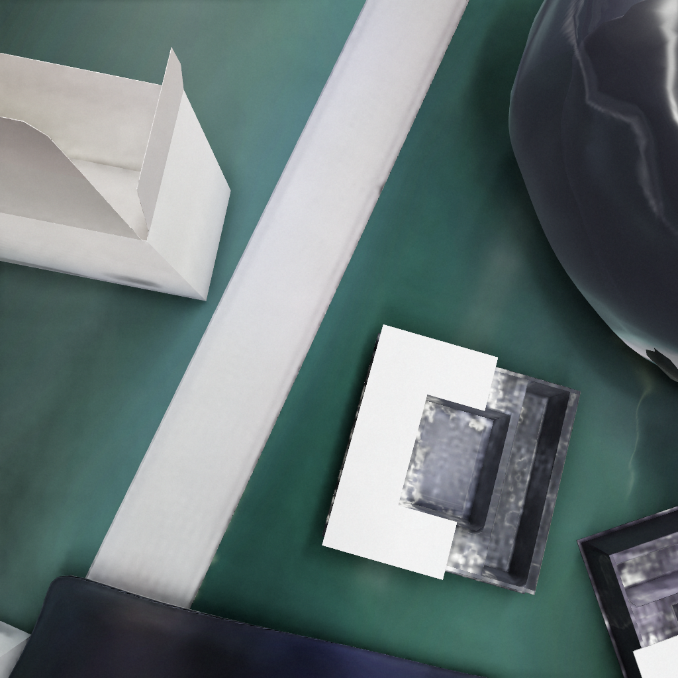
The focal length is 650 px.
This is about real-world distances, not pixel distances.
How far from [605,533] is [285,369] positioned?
149 mm

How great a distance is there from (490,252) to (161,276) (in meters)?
0.140

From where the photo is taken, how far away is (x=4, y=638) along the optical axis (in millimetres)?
246

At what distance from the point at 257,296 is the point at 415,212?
7.9 cm

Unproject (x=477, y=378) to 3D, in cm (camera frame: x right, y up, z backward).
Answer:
(5.4, -1.6, -25.8)

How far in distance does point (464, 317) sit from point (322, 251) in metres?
0.067

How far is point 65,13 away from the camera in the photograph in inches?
11.59

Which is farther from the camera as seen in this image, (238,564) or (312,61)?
(312,61)

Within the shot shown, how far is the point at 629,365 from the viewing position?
28.3cm

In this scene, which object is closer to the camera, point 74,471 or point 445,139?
point 74,471

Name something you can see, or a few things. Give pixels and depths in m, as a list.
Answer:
- white carton (110,193): 0.281 m

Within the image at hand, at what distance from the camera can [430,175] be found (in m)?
0.291

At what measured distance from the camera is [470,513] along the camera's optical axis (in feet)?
0.867

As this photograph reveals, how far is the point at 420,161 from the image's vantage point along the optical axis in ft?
0.955

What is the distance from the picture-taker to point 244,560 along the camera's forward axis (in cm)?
26.4

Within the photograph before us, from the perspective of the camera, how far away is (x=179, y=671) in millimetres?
249

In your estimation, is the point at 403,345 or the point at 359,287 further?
the point at 359,287

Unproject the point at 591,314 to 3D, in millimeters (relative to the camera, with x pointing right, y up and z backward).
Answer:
(110, 11, -285)
